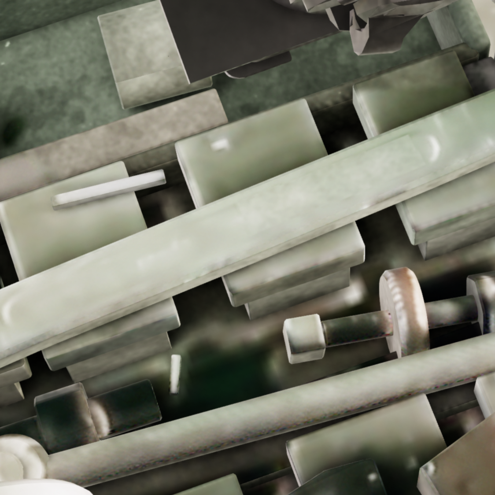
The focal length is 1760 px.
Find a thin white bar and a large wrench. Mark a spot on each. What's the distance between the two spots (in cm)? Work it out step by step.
Thin white bar: at (118, 188), depth ≈ 56.3 cm
Large wrench: at (48, 299), depth ≈ 54.5 cm
Difference across the image ≈ 4.1 cm
Depth difference = 56.3 - 54.5 = 1.8 cm
Total distance = √(difference across the image² + depth difference²) = √(4.1² + 1.8²) = 4.5 cm
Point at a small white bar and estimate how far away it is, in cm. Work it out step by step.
Location: (177, 359)
Opposite edges: (173, 395), (176, 354)
Apparent span = √((176 - 173)² + (395 - 354)²) = 41 px
Actual span ≈ 1.4 cm
Depth = focal length × actual span / apparent span = 1760 × 1.4 / 41 = 60.1 cm
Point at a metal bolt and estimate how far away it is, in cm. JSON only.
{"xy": [394, 323], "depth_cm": 55.7}
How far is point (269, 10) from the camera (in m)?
0.488
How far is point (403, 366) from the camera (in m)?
0.543
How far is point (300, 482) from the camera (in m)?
0.533
